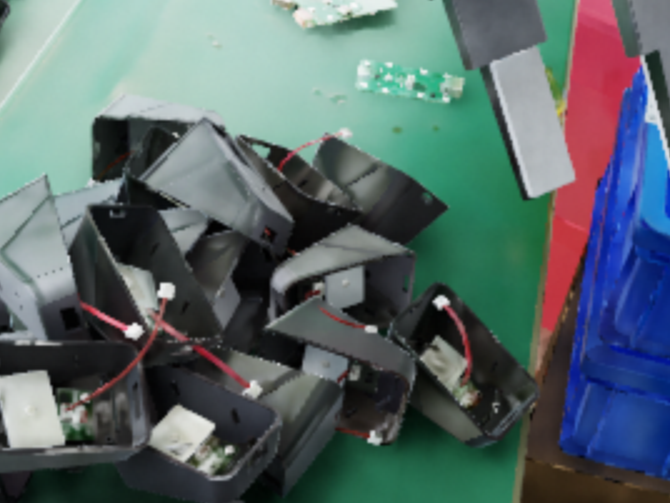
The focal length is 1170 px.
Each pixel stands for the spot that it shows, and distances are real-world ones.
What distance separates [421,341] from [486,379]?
3.5 cm

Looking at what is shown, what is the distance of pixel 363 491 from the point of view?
0.466 meters

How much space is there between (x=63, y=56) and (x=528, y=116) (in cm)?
34.8

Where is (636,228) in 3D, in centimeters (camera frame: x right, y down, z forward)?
(20.4, -1.5, 80.4)

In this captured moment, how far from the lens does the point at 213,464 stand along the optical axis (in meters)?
0.428

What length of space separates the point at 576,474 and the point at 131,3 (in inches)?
20.85

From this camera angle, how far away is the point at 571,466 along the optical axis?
966 mm

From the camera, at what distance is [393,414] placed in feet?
1.617

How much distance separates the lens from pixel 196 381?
0.441 metres

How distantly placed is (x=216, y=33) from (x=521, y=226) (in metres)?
0.225

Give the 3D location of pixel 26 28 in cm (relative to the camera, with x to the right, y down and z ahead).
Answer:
(-18.4, -13.2, 69.3)

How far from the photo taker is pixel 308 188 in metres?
0.570

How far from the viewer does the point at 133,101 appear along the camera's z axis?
1.911 ft

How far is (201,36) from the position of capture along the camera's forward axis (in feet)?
2.278

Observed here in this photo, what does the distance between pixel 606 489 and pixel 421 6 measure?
0.448 metres

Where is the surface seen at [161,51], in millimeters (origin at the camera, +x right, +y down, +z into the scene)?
(-101, -116, 678)

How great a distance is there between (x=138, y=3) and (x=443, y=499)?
1.265 ft

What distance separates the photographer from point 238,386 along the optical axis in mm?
450
